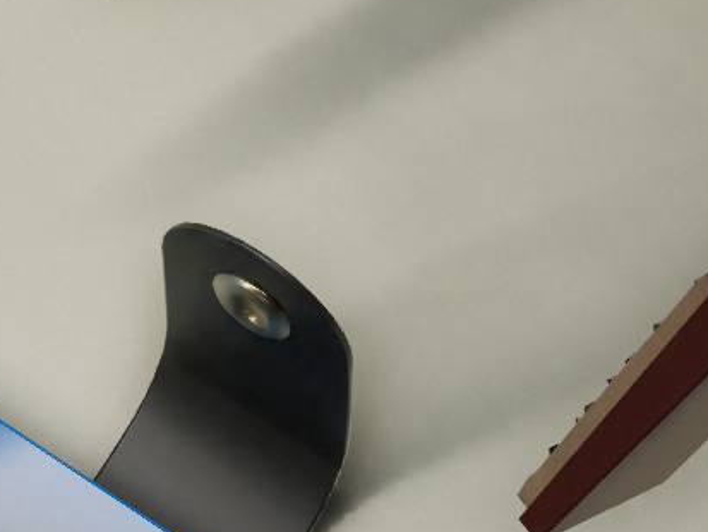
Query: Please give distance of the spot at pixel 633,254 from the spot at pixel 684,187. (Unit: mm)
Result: ~11mm
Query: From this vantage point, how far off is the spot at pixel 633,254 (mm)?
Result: ~425mm
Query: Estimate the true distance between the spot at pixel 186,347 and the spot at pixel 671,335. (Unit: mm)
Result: ~81mm
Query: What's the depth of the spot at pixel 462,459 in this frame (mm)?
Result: ~420mm
